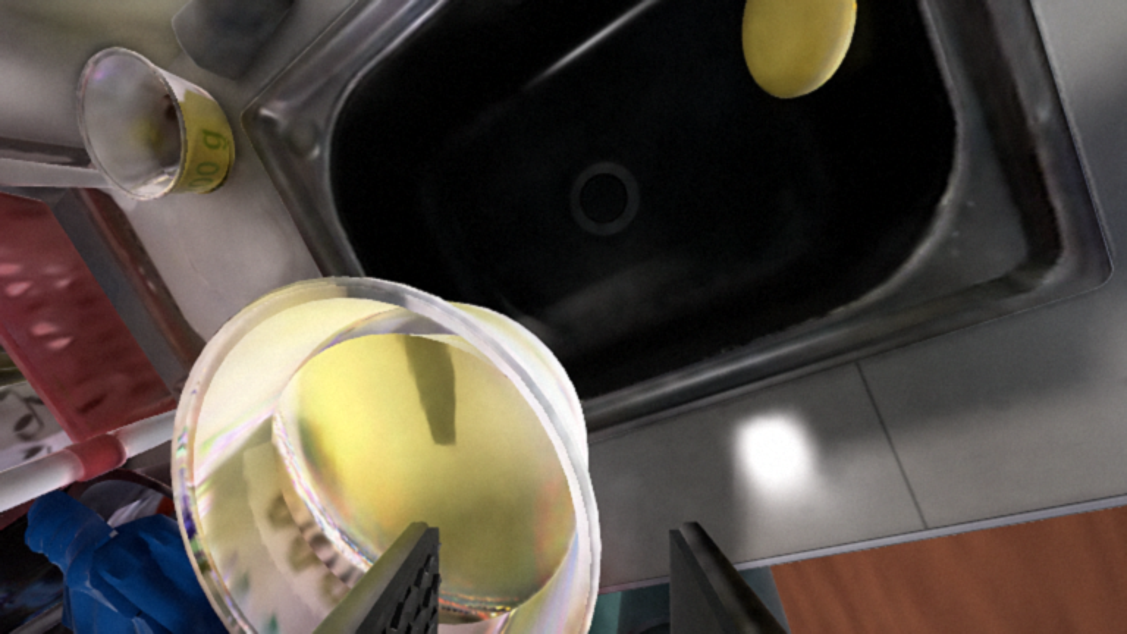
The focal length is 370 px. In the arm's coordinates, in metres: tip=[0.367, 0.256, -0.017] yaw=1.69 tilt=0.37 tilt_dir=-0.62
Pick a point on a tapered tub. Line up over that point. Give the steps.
Tapered tub: pixel (182, 131)
Going straight down, the gripper lands at: (579, 503)
Error right in the picture ≈ -0.342 m
Error up in the picture ≈ 0.143 m
Picture right, in the arm's axes = (cos(yaw), sin(yaw)) = (cos(1.69), sin(1.69)) = (-0.119, 0.993)
Picture up, in the arm's axes = (-sin(yaw), cos(yaw)) = (-0.993, -0.119)
Move = error right × picture right + error up × picture up = -0.342 × (-0.119, 0.993) + 0.143 × (-0.993, -0.119) = (-0.101, -0.357) m
New position = tip + move = (0.367, 0.256) + (-0.101, -0.357) = (0.266, -0.101) m
Length of the move = √((-0.101)² + (-0.357)²) = 0.371 m
Lined up before the move (within 0.02 m)? 0.371 ≥ 0.02, so no
